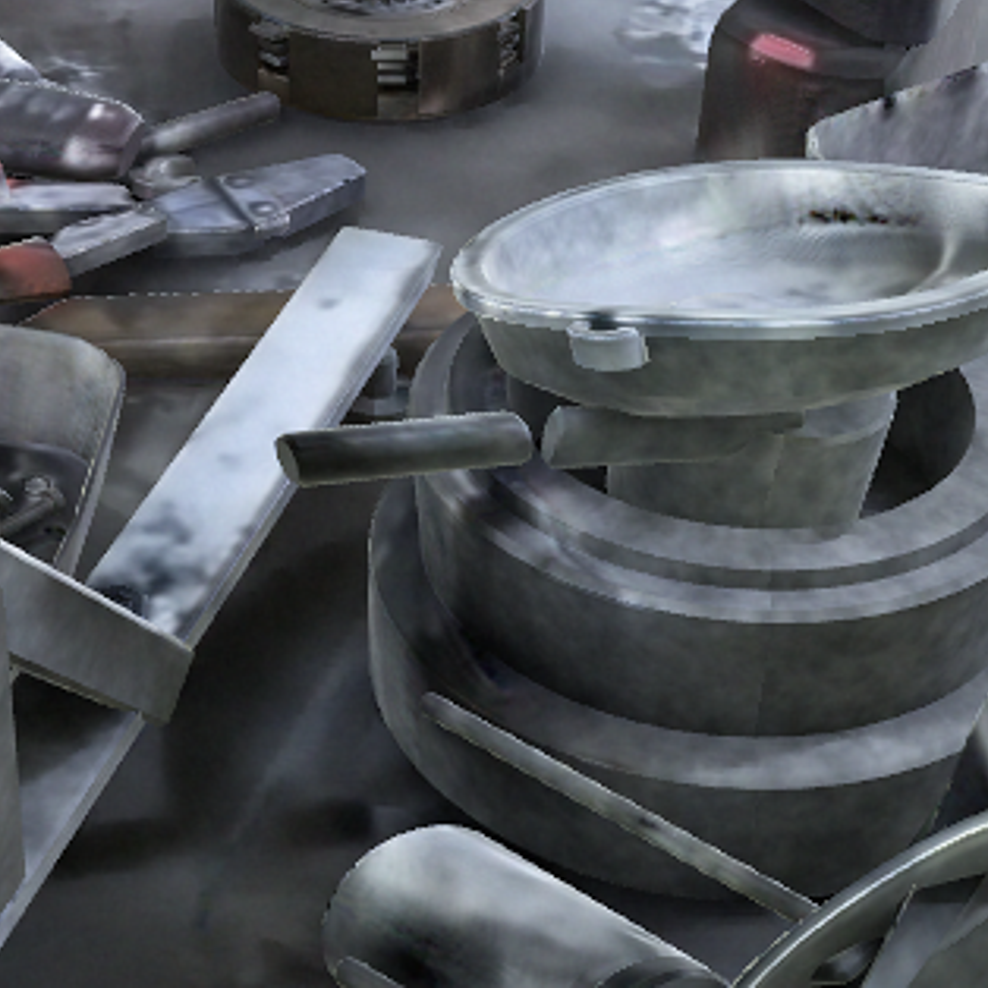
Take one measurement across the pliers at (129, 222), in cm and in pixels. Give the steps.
True span ≈ 11.4 cm
Edges: (8, 232), (349, 205)
Span in pixels = √((349 - 8)² + (232 - 205)²) = 342 px
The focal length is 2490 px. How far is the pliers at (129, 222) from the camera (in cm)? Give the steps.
Depth = focal length × true span / span in pixels = 2490 × 11.4 / 342 = 83.0 cm
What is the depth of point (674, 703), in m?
0.571
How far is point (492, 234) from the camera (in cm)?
62.3
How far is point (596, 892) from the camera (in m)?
0.592
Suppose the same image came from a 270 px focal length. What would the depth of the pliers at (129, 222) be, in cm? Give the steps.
Depth = focal length × true span / span in pixels = 270 × 11.4 / 342 = 9.0 cm
